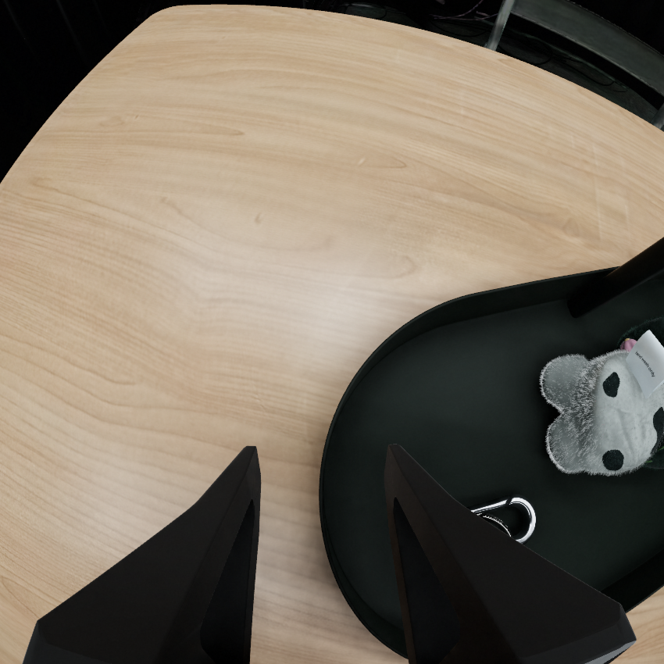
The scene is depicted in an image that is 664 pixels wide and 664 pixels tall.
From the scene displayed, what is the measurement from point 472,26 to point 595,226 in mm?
1763

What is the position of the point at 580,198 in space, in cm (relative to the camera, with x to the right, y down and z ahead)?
(15.5, -8.4, 20.4)

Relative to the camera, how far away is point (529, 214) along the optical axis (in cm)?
19.7

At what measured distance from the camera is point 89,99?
0.742 feet

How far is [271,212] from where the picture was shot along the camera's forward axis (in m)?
0.191

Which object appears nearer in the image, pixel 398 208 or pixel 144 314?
pixel 144 314

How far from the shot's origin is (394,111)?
219mm

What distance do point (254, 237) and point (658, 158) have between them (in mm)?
327

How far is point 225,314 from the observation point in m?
0.173

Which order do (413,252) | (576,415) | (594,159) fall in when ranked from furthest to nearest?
1. (594,159)
2. (413,252)
3. (576,415)

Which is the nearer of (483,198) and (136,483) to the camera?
(136,483)

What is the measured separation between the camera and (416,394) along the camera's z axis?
162 millimetres

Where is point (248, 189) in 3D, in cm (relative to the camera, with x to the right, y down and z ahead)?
(-4.4, -7.5, 19.6)

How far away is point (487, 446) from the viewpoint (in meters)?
0.155

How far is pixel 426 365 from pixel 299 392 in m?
0.055

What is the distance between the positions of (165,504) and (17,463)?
87 mm

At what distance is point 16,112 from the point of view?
0.761 m
